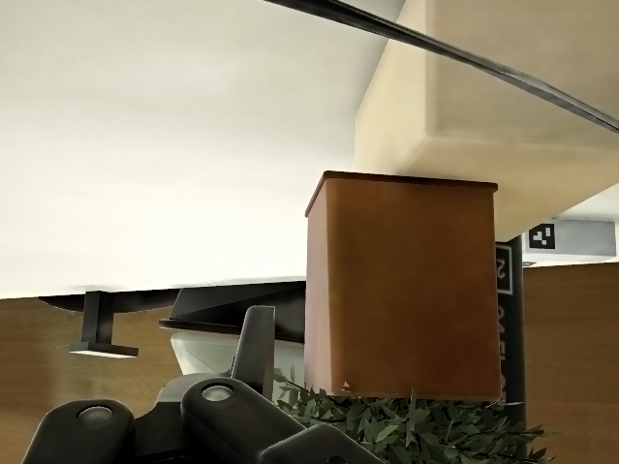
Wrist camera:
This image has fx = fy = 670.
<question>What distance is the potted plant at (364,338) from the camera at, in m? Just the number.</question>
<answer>0.205</answer>
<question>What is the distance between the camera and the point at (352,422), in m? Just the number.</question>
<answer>0.211</answer>
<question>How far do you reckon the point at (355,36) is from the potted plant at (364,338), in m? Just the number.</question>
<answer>0.121</answer>
